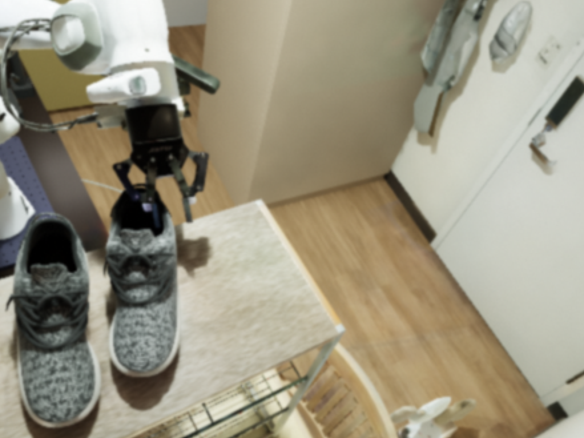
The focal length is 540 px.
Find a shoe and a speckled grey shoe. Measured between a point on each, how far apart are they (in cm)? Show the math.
Shoe: pixel (76, 374), depth ≈ 70.2 cm
Speckled grey shoe: pixel (154, 286), depth ≈ 76.6 cm
Difference in the image plane ≈ 14.0 cm
Depth difference = 76.6 - 70.2 = 6.4 cm
Distance = √(difference in the image plane² + depth difference²) = √(14.0² + 6.4²) = 15.4 cm
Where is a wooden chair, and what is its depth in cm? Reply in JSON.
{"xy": [378, 425], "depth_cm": 142.9}
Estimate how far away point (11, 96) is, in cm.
175.3
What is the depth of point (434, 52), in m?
2.222
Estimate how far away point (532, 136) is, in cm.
219.5
